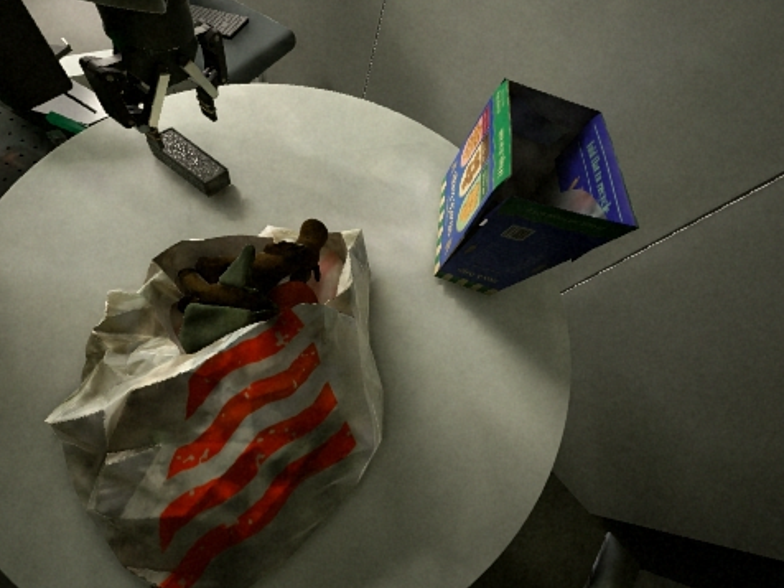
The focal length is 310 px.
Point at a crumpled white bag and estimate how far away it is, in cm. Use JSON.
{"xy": [170, 438], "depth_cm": 30.3}
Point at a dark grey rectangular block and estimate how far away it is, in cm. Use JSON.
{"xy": [188, 155], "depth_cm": 49.5}
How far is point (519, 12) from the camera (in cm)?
69.2
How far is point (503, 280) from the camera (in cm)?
51.2
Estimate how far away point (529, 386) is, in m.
0.50
